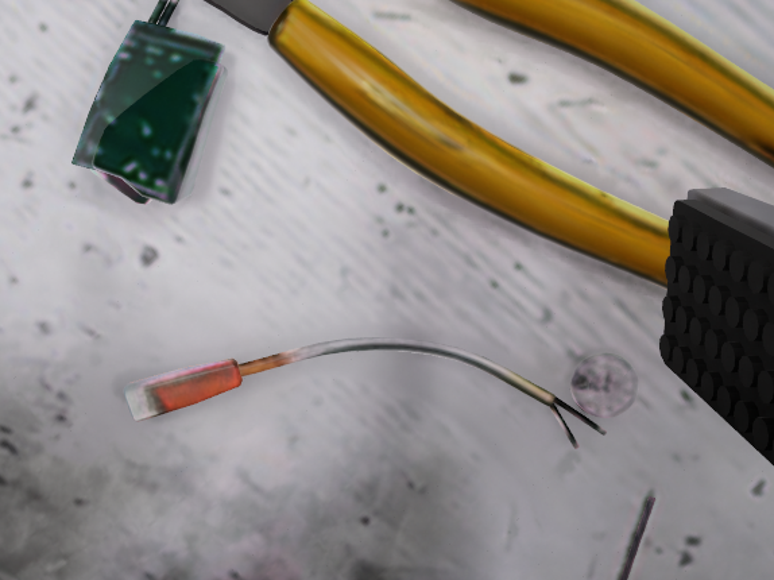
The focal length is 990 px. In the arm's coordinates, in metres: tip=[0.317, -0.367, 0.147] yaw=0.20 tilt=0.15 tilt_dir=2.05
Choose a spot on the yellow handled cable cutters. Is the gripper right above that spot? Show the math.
Yellow handled cable cutters: at (473, 149)
Going straight down, the gripper lands at: (284, 216)
Error right in the image ~ 0.038 m
Error up in the image ~ 0.013 m
Image right, in the arm's axes = (cos(yaw), sin(yaw)) = (cos(0.20), sin(0.20)) = (0.980, 0.199)
Image up, in the arm's axes = (-sin(yaw), cos(yaw)) = (-0.199, 0.980)
Move = error right * image right + error up * image up = 0.038 * (0.980, 0.199) + 0.013 * (-0.199, 0.980) = (0.035, 0.020) m
Goal = tip + move = (0.317, -0.367) + (0.035, 0.020) = (0.352, -0.347) m
Distance to move = sqrt(0.035**2 + 0.020**2) = 0.040 m
Lined up (within 0.02 m)? 0.040 >= 0.02, so no
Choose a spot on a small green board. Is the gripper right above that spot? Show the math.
Small green board: at (122, 140)
Going straight down, the gripper lands at: (284, 216)
Error right in the image ~ -0.029 m
Error up in the image ~ 0.017 m
Image right, in the arm's axes = (cos(yaw), sin(yaw)) = (cos(0.20), sin(0.20)) = (0.980, 0.199)
Image up, in the arm's axes = (-sin(yaw), cos(yaw)) = (-0.199, 0.980)
Move = error right * image right + error up * image up = -0.029 * (0.980, 0.199) + 0.017 * (-0.199, 0.980) = (-0.032, 0.011) m
Goal = tip + move = (0.317, -0.367) + (-0.032, 0.011) = (0.285, -0.356) m
Distance to move = sqrt((-0.032)**2 + 0.011**2) = 0.034 m
Lined up (within 0.02 m)? 0.034 >= 0.02, so no
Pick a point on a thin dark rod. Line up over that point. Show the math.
Thin dark rod: at (626, 571)
Going straight down, the gripper lands at: (284, 216)
Error right in the image ~ 0.072 m
Error up in the image ~ -0.081 m
Image right, in the arm's axes = (cos(yaw), sin(yaw)) = (cos(0.20), sin(0.20)) = (0.980, 0.199)
Image up, in the arm's axes = (-sin(yaw), cos(yaw)) = (-0.199, 0.980)
Move = error right * image right + error up * image up = 0.072 * (0.980, 0.199) + (-0.081) * (-0.199, 0.980) = (0.087, -0.065) m
Goal = tip + move = (0.317, -0.367) + (0.087, -0.065) = (0.404, -0.432) m
Distance to move = sqrt(0.087**2 + (-0.065)**2) = 0.109 m
Lined up to begin with (within 0.02 m)? 0.109 >= 0.02, so no
